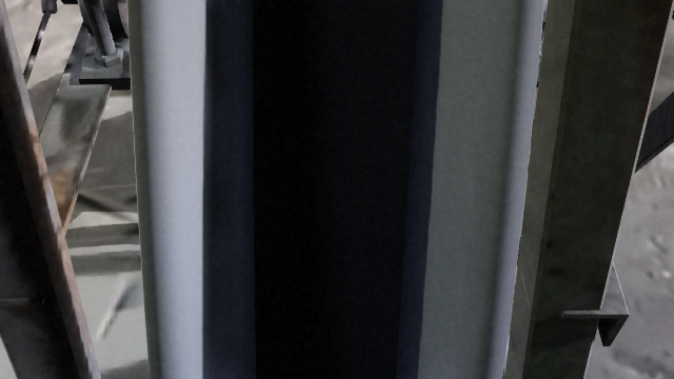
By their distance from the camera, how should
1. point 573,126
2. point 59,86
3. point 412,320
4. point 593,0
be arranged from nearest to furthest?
point 412,320 → point 593,0 → point 573,126 → point 59,86

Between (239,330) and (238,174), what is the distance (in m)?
0.02

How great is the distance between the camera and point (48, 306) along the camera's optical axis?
0.932ft

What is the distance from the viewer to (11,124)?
230 mm

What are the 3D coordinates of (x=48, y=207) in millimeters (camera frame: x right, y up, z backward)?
(-106, -7, -271)

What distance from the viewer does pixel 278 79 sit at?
0.262ft

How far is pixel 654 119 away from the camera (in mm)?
424

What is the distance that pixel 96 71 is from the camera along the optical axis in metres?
0.35

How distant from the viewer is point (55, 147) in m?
0.33

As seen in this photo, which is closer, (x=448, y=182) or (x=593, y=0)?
(x=448, y=182)

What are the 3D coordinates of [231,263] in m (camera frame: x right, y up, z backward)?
(-0.013, -0.009, -0.088)

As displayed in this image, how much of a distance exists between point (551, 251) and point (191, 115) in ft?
0.65

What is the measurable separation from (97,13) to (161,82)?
284 mm

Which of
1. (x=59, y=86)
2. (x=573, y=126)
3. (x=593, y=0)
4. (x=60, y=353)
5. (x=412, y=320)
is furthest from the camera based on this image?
(x=59, y=86)

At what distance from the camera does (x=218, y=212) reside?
0.08 meters

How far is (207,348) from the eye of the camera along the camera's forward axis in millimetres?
87

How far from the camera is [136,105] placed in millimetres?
72

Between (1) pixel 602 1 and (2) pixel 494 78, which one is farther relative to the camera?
(1) pixel 602 1

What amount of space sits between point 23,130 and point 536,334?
0.20 meters

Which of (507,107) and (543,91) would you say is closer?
(507,107)

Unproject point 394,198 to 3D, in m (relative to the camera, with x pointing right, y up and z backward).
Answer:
(0.007, -0.001, -0.084)

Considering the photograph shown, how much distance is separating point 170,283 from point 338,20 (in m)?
0.03
